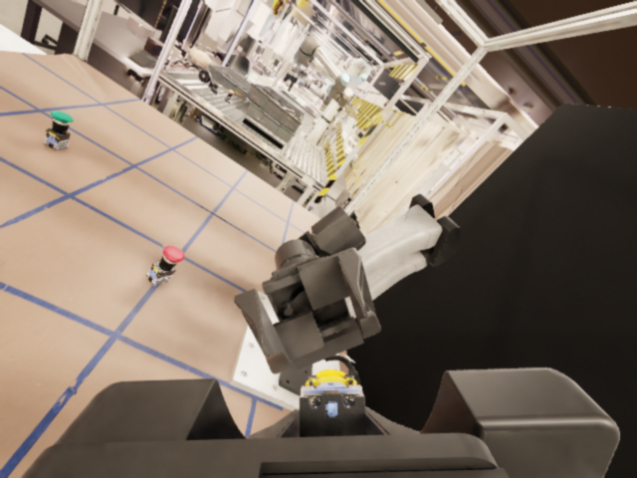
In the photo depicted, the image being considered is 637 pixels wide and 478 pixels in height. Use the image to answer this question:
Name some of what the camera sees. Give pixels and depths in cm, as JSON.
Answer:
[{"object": "red button", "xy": [172, 253], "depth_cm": 54.6}, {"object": "green button", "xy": [60, 119], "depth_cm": 64.0}]

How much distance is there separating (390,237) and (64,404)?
0.48 metres

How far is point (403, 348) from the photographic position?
48.55 inches

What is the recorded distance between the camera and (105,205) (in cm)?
64.3

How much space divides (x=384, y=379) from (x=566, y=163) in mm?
1059

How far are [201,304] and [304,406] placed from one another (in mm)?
536

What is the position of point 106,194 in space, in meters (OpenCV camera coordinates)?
(-0.481, -0.100, 0.669)

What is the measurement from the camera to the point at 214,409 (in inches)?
1.92

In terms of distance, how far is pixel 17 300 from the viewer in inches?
16.26

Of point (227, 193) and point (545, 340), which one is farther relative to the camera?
point (227, 193)

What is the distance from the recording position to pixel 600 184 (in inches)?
35.74

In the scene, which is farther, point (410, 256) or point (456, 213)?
point (456, 213)

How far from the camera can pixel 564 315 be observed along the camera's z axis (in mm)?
800

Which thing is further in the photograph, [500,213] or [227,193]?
[500,213]

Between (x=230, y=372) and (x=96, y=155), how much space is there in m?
0.64

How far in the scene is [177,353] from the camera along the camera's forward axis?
0.50 metres

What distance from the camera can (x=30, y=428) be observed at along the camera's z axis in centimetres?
33.0

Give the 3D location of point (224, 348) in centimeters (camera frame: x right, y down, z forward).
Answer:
(-17.9, 20.7, 56.1)
